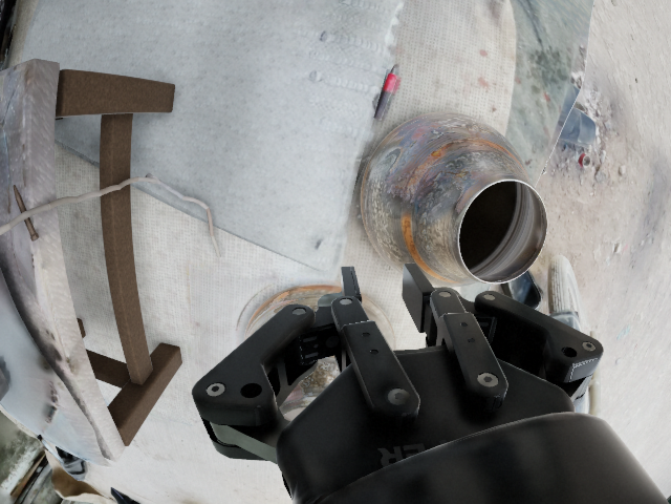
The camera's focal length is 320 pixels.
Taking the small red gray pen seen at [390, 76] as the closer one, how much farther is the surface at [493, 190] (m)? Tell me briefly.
Looks like 0.066 m.
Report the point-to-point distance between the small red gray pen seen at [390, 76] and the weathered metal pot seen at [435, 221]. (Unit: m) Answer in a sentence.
They're about 0.214 m apart.
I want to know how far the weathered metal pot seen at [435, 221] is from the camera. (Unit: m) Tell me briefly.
0.316 m.
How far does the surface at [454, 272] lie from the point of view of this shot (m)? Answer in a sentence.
The depth is 0.342 m.
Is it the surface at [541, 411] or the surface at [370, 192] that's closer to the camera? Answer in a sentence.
The surface at [541, 411] is the nearer one.
